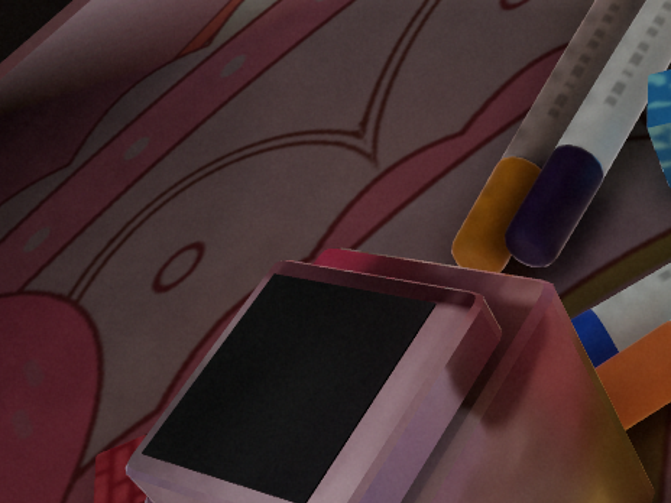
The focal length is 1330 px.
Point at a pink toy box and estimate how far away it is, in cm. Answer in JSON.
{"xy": [373, 398], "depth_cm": 20.0}
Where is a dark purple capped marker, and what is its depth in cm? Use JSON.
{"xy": [573, 171], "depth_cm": 31.4}
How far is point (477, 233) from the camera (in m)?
0.311
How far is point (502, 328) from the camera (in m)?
0.217
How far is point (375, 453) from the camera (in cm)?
19.3
